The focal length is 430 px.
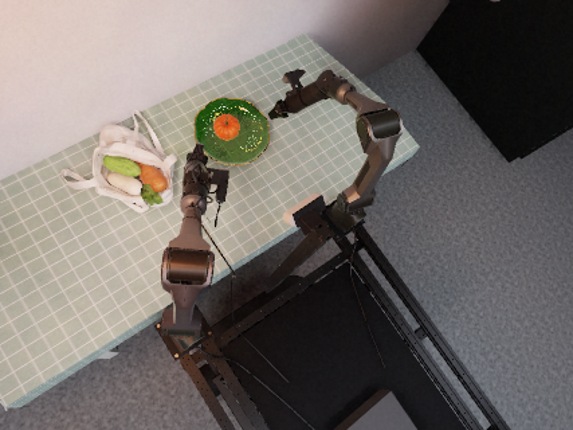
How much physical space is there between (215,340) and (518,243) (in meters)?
1.93

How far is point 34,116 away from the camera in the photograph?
1095 millimetres

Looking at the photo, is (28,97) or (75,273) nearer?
(28,97)

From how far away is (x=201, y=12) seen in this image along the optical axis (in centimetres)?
116.9

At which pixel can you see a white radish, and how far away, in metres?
(136, 188), 1.225 metres

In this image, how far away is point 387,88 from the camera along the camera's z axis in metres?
2.59

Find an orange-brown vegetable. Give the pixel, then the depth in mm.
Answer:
(160, 184), 1229 mm

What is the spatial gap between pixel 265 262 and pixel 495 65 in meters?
1.61

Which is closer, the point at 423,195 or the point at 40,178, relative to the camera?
the point at 40,178

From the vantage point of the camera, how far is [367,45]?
2.15m

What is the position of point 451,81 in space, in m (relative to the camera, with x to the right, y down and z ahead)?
(0.989, -0.800, 2.592)

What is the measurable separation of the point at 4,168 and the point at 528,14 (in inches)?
89.05

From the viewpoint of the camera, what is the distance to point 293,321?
1.29 metres

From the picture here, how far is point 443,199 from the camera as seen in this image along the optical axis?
2.42m

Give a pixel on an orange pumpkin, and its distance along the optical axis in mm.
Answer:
(224, 122), 1375 mm

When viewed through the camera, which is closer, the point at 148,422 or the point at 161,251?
the point at 161,251

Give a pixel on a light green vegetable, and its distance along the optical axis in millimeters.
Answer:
(124, 167), 1224 millimeters

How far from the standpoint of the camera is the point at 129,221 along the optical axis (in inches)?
49.74

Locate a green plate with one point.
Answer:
(223,151)

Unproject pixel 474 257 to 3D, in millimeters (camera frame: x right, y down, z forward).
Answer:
(1015, 229, 2337)

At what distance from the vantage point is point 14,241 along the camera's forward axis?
3.868ft

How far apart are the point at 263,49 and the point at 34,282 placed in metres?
1.06
